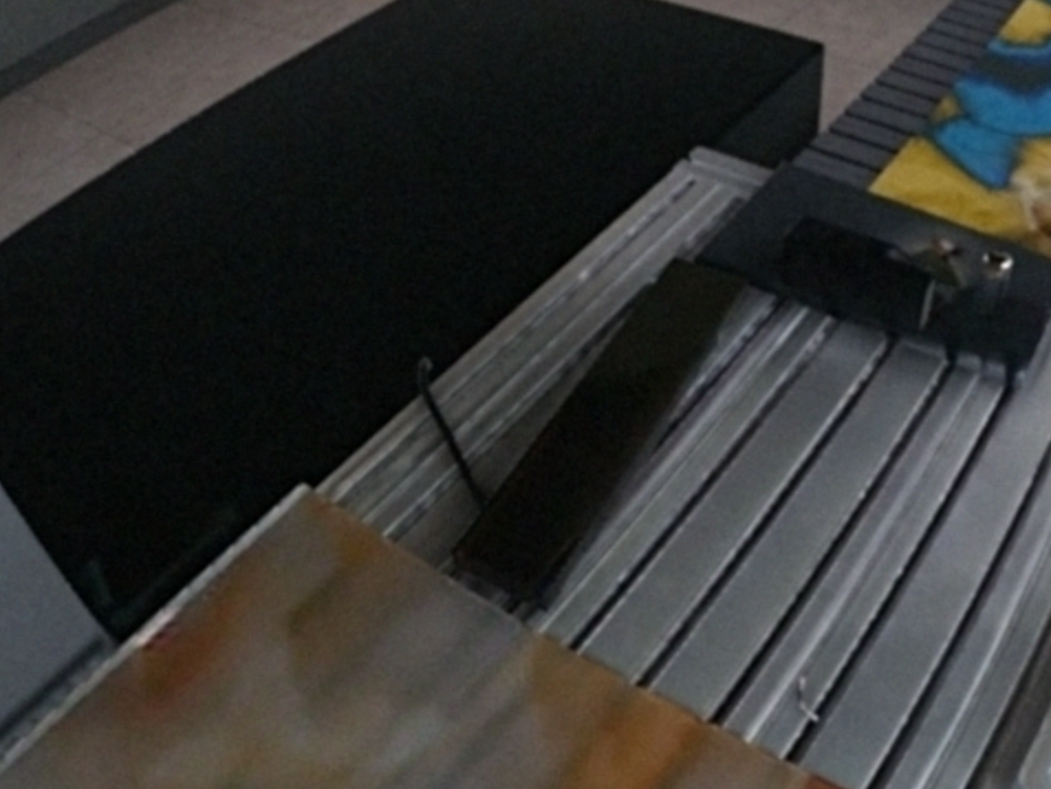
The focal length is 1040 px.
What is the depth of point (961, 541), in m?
0.52
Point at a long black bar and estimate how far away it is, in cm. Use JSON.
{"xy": [591, 483], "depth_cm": 53.8}
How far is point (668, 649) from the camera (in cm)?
49.8
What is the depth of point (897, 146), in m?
0.98
